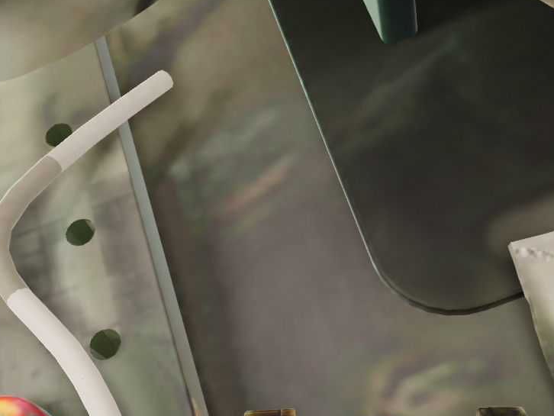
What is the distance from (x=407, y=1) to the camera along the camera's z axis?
190mm

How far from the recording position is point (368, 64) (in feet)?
0.656

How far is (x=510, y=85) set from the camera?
0.623ft

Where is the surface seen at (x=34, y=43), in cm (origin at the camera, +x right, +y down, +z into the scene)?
(-2.1, -1.4, 7.6)

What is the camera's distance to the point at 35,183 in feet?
0.566

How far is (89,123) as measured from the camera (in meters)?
0.185

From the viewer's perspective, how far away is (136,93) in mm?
192

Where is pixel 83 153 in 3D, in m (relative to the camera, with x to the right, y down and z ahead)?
(-0.040, -0.011, 0.183)

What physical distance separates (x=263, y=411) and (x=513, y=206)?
0.253ft

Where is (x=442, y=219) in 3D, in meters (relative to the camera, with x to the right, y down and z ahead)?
(0.035, 0.002, 0.178)

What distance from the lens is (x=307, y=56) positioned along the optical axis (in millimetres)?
205

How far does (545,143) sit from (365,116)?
1.58 inches

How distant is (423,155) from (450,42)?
3.1cm

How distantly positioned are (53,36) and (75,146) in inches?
4.16

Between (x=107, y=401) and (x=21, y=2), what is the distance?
89 millimetres

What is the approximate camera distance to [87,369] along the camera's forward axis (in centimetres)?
14.7

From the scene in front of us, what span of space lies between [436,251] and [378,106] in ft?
0.127

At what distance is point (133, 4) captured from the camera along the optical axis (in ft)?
0.267
